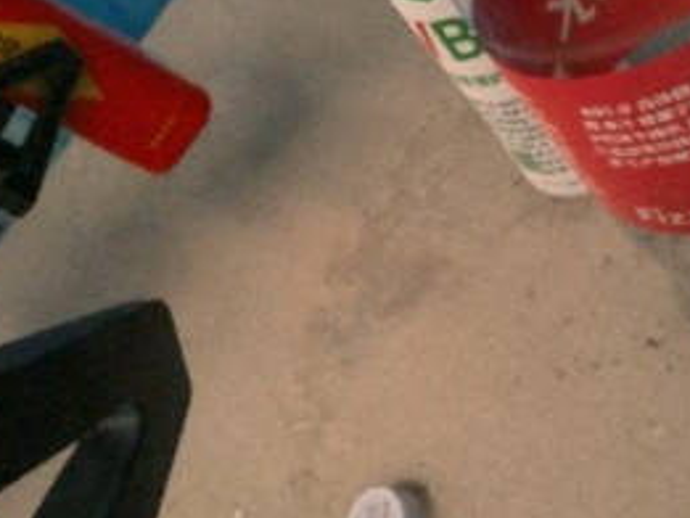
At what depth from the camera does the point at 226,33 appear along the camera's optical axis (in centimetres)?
65.1

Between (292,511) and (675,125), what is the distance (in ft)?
0.88

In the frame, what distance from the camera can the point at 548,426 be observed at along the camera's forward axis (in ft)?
0.83

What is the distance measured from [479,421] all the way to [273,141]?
288mm

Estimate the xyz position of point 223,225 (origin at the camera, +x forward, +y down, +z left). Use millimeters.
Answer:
(488, -23, 77)

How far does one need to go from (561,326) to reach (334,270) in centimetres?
15.0

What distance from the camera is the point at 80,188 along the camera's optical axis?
68.8 cm

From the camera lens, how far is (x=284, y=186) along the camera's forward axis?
462 millimetres

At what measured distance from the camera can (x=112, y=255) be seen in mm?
577

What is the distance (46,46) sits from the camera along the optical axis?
0.35 meters

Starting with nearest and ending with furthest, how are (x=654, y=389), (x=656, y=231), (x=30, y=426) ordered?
(x=30, y=426), (x=656, y=231), (x=654, y=389)

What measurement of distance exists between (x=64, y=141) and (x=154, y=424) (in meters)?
0.82

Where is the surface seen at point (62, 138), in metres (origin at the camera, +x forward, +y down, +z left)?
(0.834, -0.135, 0.305)

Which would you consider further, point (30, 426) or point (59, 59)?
point (59, 59)

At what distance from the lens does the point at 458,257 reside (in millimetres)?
328

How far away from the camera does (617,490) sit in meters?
0.23

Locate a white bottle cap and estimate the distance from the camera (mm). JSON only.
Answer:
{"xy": [384, 514], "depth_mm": 271}
